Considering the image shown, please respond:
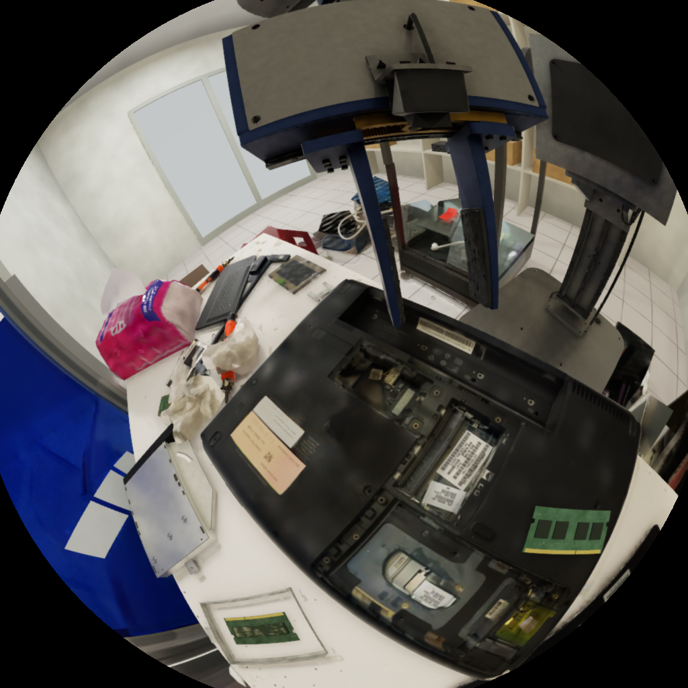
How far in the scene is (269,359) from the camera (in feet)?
0.706

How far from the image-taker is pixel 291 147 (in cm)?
9.9

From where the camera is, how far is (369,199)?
0.097 meters

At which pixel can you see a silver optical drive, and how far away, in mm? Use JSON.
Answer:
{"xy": [160, 492], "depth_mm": 179}

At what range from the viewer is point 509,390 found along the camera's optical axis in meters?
0.161

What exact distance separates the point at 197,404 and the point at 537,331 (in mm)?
889

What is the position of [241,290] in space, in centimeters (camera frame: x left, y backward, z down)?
(15.0, -34.6, -7.8)

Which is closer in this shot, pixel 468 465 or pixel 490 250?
pixel 490 250

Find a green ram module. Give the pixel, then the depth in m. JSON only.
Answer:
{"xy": [278, 620], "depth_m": 0.105}

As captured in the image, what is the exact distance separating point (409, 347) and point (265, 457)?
0.143 m

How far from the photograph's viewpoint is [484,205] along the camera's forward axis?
0.093m

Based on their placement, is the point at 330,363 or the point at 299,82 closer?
the point at 299,82

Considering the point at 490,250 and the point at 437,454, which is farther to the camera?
the point at 437,454

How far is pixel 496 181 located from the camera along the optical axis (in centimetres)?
60.5

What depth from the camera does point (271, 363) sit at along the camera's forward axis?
21.2 centimetres

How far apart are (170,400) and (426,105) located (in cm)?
31.1

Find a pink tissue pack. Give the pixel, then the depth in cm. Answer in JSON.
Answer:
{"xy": [151, 325], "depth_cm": 27.8}

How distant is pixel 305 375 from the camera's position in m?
0.196

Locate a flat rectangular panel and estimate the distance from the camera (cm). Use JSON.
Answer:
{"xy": [286, 275], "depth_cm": 34.8}

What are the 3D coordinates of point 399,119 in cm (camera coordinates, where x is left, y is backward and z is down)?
(-2.4, -7.6, -9.6)

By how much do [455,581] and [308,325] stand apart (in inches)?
9.06
